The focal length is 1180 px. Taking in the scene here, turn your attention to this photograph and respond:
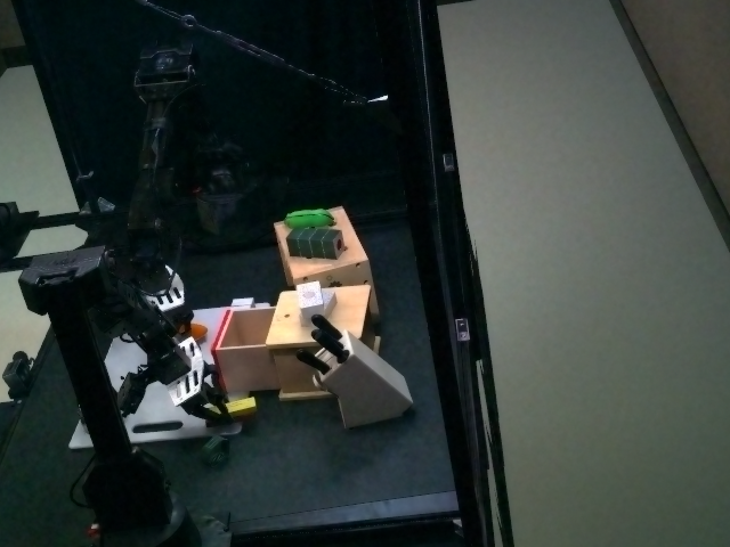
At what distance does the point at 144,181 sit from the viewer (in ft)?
6.294

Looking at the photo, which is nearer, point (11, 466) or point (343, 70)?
point (11, 466)

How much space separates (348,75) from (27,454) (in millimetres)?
967

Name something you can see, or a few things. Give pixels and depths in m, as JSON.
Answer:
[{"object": "white block", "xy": [306, 292], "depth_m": 1.832}, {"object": "bright green oblong toy", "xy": [317, 220], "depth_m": 2.040}]

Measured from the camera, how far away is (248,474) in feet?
5.642

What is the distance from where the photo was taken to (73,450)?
1837 mm

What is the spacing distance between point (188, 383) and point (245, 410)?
111 mm

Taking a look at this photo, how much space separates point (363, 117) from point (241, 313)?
0.622 metres

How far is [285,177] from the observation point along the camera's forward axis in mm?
2495

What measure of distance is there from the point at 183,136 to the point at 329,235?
628mm

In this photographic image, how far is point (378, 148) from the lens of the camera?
95.51 inches

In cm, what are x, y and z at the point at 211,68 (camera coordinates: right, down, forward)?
(-31.4, -42.0, 242.1)

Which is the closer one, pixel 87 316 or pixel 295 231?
pixel 87 316

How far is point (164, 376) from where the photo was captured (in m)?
1.739

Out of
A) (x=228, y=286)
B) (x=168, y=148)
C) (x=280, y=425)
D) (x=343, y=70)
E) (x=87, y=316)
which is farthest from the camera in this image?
(x=343, y=70)

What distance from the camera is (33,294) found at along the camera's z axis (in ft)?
4.408

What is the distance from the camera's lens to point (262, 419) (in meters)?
1.825

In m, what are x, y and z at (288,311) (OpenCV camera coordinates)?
(-0.122, 0.061, 1.872)
